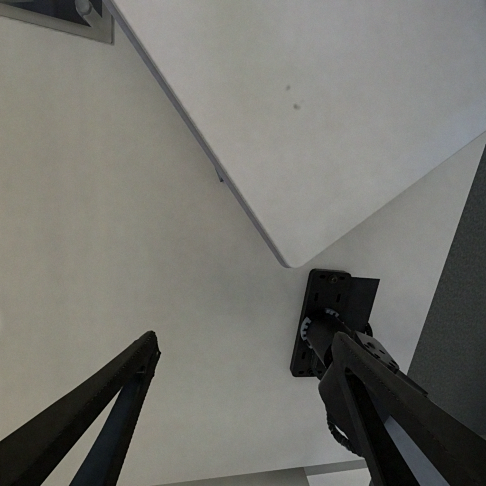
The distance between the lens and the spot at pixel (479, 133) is 144mm.
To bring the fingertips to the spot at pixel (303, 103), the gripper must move 40mm to the right, 121mm up and 88mm forward.
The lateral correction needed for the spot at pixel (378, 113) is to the right.
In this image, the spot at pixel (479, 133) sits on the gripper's right.
